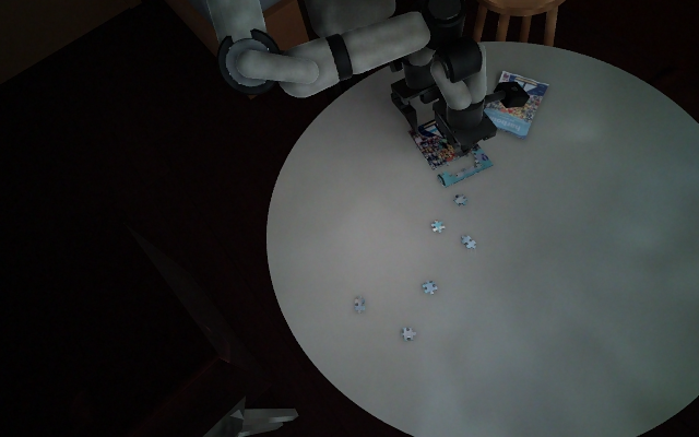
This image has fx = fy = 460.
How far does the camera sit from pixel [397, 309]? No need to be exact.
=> That's 75 centimeters.
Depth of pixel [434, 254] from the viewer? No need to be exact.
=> The depth is 78 centimeters.
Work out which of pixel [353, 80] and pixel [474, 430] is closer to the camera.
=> Pixel [474, 430] is in front.
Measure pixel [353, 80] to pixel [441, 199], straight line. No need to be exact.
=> Roughly 52 centimeters.
